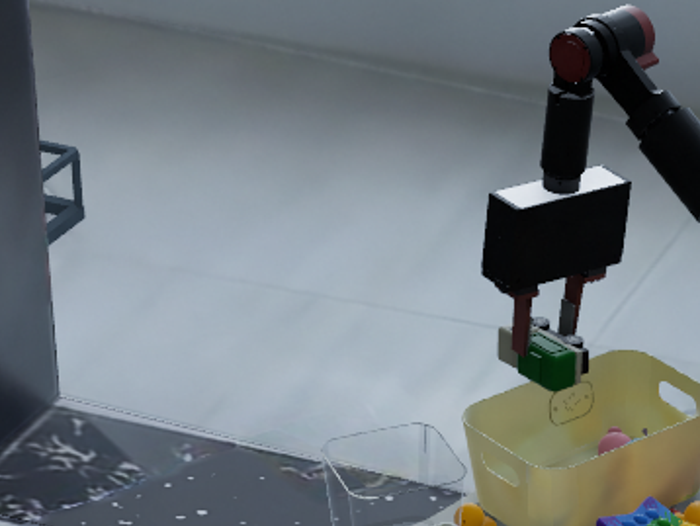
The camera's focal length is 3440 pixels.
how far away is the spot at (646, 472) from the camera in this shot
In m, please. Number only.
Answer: 3.40
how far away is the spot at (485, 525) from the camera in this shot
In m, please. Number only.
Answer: 3.38
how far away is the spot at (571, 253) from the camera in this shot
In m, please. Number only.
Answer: 3.27
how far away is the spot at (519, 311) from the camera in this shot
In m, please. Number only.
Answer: 3.30
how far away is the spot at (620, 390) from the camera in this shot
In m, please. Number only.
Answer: 3.55
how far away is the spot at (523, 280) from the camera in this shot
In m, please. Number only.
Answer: 3.25
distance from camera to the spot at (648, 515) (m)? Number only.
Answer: 3.35
